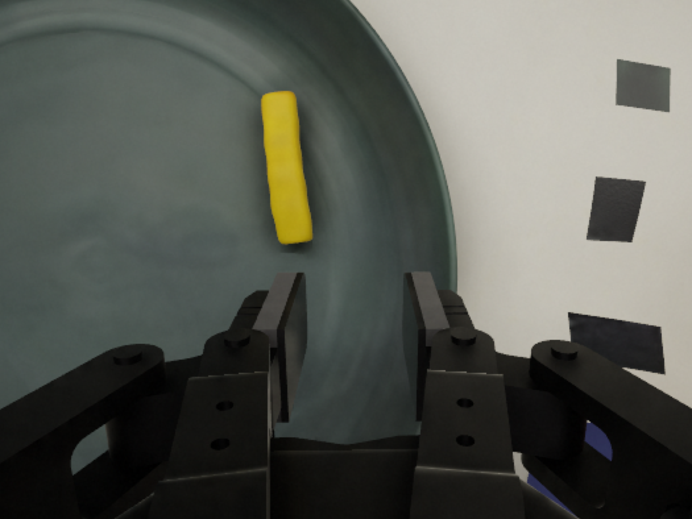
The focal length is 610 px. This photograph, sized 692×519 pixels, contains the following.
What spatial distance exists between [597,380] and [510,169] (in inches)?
5.42

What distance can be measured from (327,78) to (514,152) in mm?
75

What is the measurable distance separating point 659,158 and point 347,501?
0.20 metres

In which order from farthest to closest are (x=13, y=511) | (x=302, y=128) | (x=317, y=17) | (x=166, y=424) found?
(x=302, y=128), (x=317, y=17), (x=166, y=424), (x=13, y=511)

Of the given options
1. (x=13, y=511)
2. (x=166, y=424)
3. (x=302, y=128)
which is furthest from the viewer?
(x=302, y=128)

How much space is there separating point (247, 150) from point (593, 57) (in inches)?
5.33

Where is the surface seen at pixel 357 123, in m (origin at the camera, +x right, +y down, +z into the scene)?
(0.004, -0.049, 0.219)

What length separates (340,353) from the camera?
22.3 centimetres

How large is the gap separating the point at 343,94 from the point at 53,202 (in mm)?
110

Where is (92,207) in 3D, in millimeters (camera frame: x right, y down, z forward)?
(-90, -19, 225)

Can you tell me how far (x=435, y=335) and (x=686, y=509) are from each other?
52 mm

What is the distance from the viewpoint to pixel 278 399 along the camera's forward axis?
0.422 ft

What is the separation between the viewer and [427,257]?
0.20 metres

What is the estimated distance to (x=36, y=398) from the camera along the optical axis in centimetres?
10.2

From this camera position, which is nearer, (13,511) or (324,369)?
(13,511)

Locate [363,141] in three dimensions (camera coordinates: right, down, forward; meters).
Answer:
(0.006, -0.043, 0.220)

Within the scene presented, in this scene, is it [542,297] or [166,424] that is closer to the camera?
[166,424]

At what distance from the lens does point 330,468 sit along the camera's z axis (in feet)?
0.28

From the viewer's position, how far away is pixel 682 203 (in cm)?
22.5

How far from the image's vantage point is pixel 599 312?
0.23m

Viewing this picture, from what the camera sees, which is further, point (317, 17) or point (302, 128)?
point (302, 128)

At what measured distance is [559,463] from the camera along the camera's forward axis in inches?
4.39

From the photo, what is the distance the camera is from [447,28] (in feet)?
0.74
